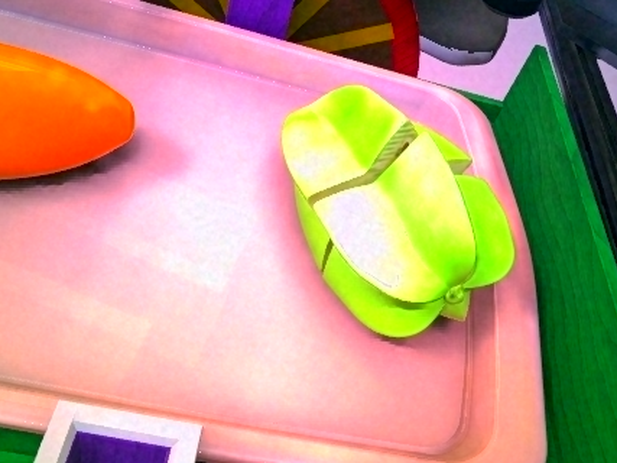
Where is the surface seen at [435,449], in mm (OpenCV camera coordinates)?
(29, 50, 143)

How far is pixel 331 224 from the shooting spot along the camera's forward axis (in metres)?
0.141

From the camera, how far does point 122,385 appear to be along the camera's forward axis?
136 mm

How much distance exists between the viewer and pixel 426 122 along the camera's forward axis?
0.225m

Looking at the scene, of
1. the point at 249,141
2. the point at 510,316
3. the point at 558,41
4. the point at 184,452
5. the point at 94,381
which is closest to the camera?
the point at 184,452

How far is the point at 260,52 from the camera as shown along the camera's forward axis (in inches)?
8.56

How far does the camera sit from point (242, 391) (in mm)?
141

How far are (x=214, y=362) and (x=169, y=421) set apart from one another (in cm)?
4.8

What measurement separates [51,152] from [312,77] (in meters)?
0.099

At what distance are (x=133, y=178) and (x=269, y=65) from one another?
7.1cm

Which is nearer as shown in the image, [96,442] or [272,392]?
[96,442]

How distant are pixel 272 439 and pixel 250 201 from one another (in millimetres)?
76

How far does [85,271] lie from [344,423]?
72 mm

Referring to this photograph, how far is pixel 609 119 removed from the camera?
36.9 cm

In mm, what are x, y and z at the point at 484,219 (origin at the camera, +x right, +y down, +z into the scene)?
(43, -3, 149)

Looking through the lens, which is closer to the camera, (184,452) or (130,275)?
(184,452)

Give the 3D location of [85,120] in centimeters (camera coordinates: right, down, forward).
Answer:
(-5.5, -2.7, 15.5)

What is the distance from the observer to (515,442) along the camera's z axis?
0.137m

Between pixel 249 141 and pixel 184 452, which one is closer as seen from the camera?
pixel 184 452

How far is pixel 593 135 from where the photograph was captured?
358 mm

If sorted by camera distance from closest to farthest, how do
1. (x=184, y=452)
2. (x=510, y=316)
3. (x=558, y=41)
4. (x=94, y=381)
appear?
(x=184, y=452) < (x=94, y=381) < (x=510, y=316) < (x=558, y=41)

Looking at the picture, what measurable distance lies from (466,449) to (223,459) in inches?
2.20

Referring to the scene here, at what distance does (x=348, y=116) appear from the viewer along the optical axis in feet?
0.521
